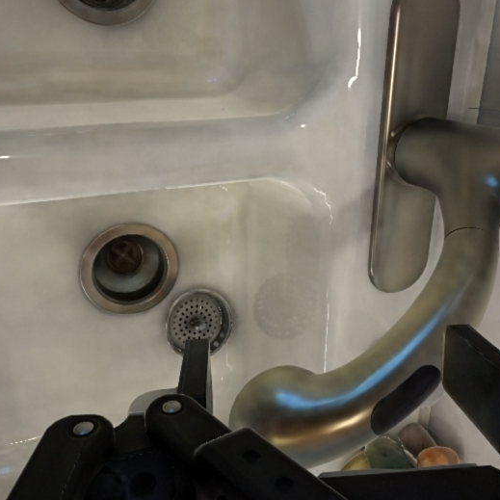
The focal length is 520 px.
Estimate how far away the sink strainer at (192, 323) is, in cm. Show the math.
True span ≈ 8.9 cm
Opposite edges: (164, 323), (233, 323)
Span in pixels = 233 - 164 = 69 px
Distance = focal length · true span / span in pixels = 520 · 8.9 / 69 = 67.1 cm
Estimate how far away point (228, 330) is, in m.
0.650
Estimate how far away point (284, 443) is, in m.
0.236
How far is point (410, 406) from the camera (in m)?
0.237
